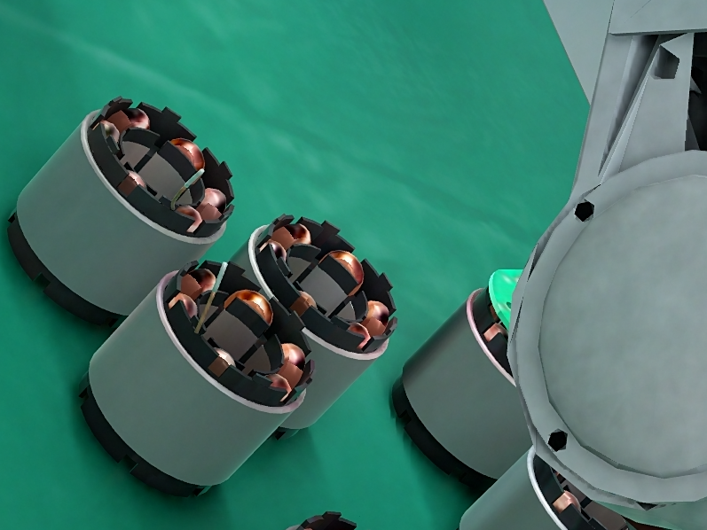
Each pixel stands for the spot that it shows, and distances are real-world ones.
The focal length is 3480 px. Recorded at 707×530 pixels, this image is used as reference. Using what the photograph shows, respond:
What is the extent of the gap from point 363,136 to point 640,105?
1.447 ft

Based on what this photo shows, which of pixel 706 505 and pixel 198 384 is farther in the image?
pixel 198 384

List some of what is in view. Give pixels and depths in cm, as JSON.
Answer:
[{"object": "stator", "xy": [189, 368], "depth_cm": 80.9}]

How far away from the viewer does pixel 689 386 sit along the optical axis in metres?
0.572

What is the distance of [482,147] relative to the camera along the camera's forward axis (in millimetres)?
1084

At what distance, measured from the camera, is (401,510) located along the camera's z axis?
898mm

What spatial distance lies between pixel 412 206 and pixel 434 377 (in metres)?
0.114

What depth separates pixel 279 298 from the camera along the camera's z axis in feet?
2.805

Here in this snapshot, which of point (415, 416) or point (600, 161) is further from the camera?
point (415, 416)

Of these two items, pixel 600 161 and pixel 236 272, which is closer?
pixel 600 161

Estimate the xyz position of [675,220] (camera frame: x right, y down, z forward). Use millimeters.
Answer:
(54, -7, 582)

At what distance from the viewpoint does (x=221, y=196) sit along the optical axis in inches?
33.96

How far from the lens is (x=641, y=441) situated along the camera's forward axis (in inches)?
22.63

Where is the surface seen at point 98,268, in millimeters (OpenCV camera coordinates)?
(-62, 1, 848)

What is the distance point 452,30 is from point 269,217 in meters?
0.190

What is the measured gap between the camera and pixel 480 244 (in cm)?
103.6

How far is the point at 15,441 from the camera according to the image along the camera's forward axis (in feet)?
2.639

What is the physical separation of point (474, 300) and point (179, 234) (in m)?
0.111
